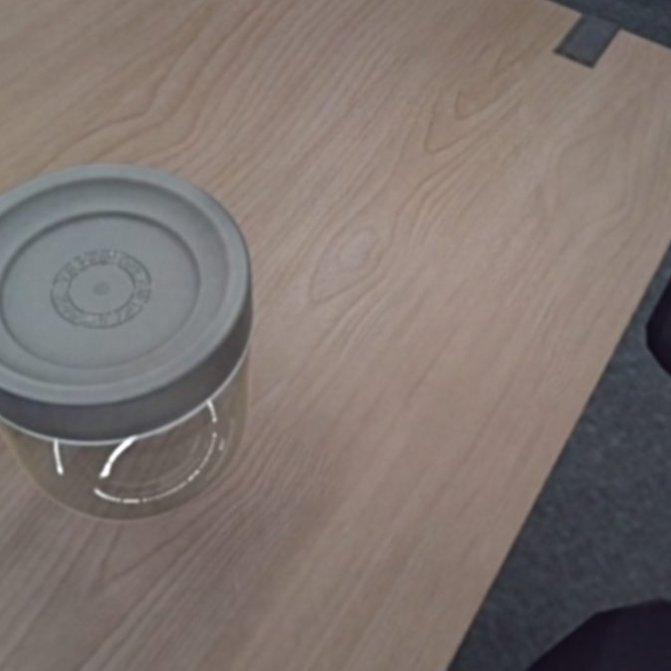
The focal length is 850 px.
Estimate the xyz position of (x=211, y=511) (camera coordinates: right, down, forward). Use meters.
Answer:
(-0.040, 0.057, 0.274)

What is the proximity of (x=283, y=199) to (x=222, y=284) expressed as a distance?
140 millimetres

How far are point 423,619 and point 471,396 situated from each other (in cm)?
8.2

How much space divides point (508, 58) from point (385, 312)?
0.558 feet

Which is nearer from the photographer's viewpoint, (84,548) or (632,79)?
(84,548)

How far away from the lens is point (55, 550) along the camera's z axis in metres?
0.264

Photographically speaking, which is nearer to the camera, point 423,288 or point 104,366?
point 104,366

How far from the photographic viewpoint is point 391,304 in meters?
0.327

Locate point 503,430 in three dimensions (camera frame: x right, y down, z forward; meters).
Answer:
(0.059, 0.033, 0.299)

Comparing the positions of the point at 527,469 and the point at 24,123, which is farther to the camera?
the point at 24,123

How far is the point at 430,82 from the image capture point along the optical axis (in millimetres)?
403

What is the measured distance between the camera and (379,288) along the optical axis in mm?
331

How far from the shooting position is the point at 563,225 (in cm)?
35.6

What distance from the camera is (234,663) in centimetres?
24.9

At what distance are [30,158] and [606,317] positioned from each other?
24.5cm

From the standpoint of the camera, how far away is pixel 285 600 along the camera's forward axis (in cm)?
26.0

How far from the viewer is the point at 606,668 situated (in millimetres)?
417
